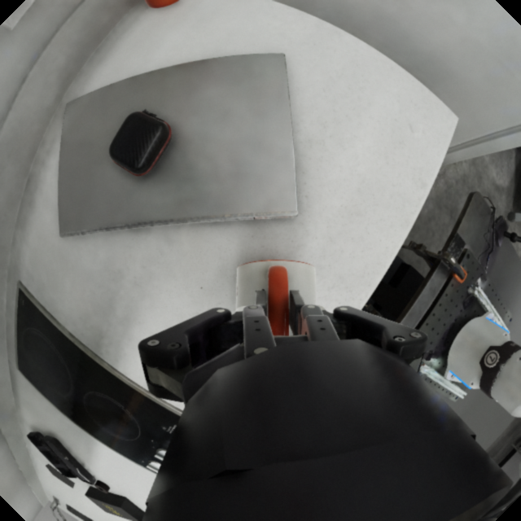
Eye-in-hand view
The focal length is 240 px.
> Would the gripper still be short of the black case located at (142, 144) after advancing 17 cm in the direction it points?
Nope.
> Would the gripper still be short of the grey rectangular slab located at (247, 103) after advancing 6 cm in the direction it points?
Yep.
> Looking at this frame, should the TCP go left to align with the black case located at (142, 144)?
Yep.
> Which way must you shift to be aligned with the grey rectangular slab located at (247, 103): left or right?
Left.
